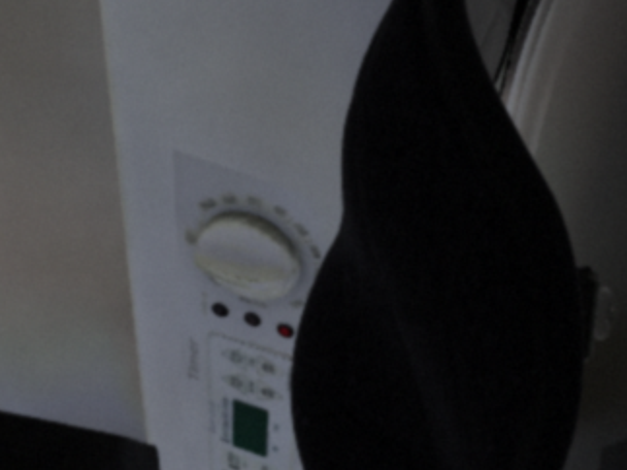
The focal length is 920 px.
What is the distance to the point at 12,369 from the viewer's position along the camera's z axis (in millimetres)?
886

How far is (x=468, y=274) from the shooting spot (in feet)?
0.451

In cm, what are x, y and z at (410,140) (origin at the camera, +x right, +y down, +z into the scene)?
(1.6, -1.5, 15.0)

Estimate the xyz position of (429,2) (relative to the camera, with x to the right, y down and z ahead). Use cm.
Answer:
(1.9, -3.8, 14.9)

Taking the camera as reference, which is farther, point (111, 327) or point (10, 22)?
point (111, 327)

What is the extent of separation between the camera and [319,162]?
1.247 ft

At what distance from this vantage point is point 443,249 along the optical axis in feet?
0.473

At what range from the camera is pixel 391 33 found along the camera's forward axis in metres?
0.161

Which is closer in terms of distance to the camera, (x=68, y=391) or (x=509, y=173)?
(x=509, y=173)

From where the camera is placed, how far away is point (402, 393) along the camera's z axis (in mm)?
190

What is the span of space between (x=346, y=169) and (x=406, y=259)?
0.102ft

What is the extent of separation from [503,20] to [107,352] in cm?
68.4

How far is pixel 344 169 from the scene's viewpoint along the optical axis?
0.184 m

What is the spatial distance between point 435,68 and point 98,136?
0.578 m

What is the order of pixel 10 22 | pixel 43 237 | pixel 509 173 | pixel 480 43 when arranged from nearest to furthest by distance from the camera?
pixel 509 173, pixel 480 43, pixel 10 22, pixel 43 237

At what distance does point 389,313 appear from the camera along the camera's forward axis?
0.182 meters

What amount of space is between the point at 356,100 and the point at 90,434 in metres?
0.114
